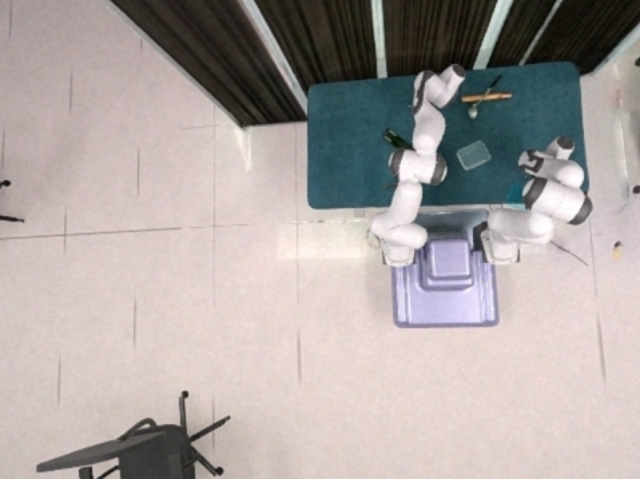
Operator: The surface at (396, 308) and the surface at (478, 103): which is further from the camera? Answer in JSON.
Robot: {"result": "surface at (396, 308)"}
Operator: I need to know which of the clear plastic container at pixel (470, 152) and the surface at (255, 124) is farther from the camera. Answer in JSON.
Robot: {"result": "surface at (255, 124)"}
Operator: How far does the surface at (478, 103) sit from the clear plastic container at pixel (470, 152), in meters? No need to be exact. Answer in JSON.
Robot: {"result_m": 0.3}
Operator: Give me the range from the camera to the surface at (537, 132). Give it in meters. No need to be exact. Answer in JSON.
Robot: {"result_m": 2.0}
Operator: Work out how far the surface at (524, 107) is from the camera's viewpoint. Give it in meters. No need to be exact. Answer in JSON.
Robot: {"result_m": 2.0}
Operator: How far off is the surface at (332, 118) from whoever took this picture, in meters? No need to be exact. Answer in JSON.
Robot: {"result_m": 2.2}
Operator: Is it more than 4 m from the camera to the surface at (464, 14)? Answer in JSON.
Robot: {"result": false}
